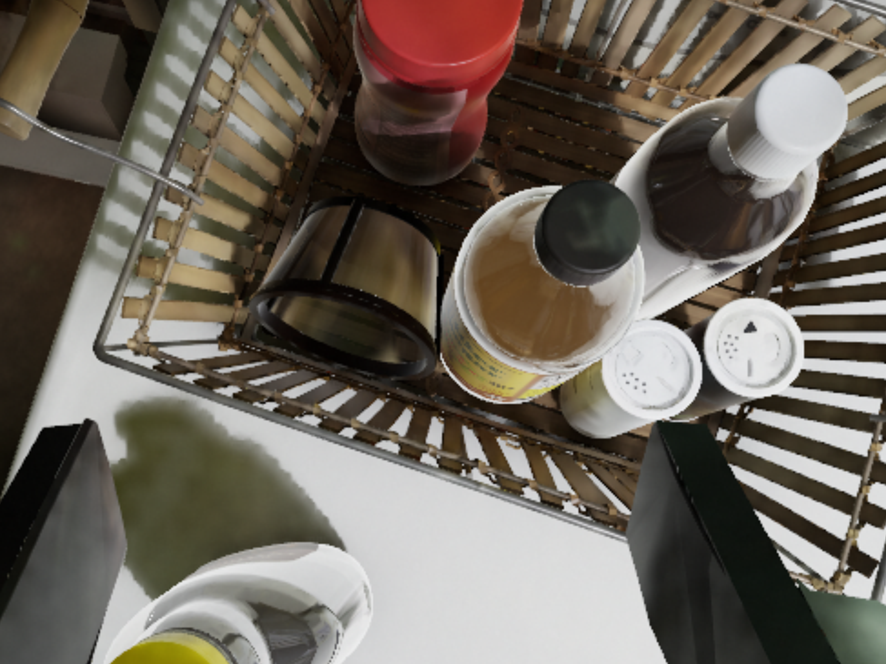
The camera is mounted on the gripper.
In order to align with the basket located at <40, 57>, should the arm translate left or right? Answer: Left.
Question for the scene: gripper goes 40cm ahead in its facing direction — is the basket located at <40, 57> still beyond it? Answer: Nope.
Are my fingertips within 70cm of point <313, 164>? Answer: Yep.
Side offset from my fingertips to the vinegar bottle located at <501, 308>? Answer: Right by 4.3cm.
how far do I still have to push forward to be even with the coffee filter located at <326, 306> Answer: 30.0cm.
